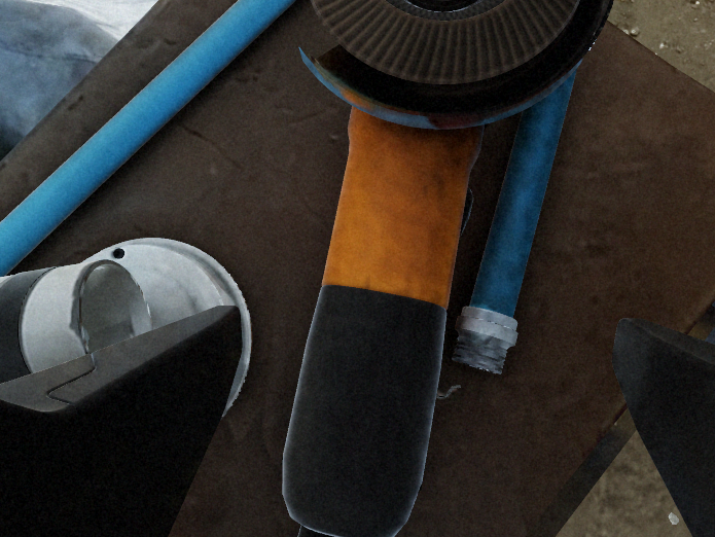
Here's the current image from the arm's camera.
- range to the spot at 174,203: 31 cm
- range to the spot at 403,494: 22 cm
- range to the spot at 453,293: 29 cm
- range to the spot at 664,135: 30 cm
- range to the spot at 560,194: 29 cm
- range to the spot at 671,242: 29 cm
